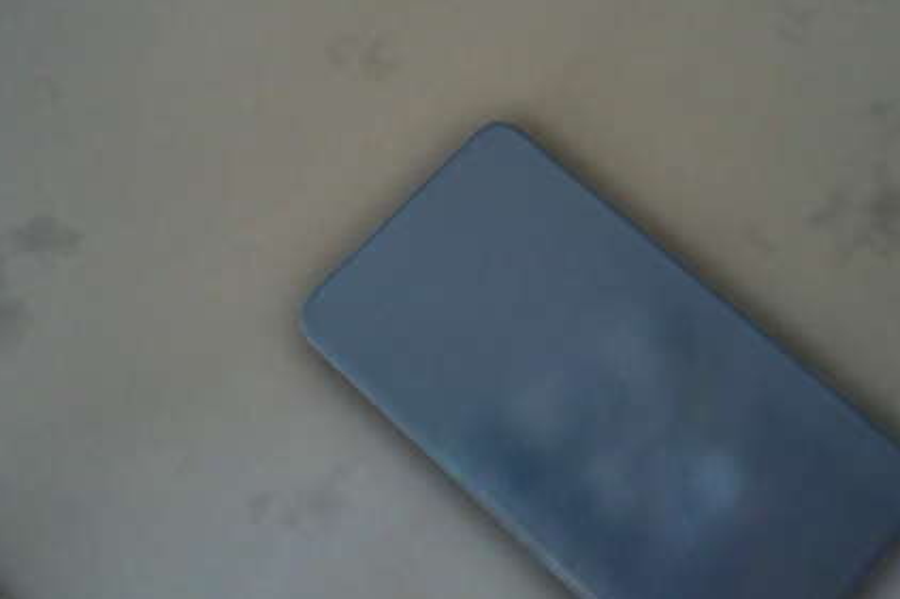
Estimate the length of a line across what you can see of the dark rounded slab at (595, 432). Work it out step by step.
Physical size ≈ 8.4 cm
Edge pixels: (507, 526), (724, 296)
Apparent size = √((724 − 507)² + (526 − 296)²) = 316 px
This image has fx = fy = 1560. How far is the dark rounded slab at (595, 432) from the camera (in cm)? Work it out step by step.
Distance from the camera = focal length × physical size / apparent size = 1560 × 8.4 / 316 = 41.5 cm
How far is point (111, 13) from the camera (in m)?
0.479
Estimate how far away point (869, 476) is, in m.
0.397
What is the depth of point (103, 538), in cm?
41.7
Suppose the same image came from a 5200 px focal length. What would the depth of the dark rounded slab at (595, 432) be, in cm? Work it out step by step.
Distance from the camera = focal length × physical size / apparent size = 5200 × 8.4 / 316 = 138.2 cm
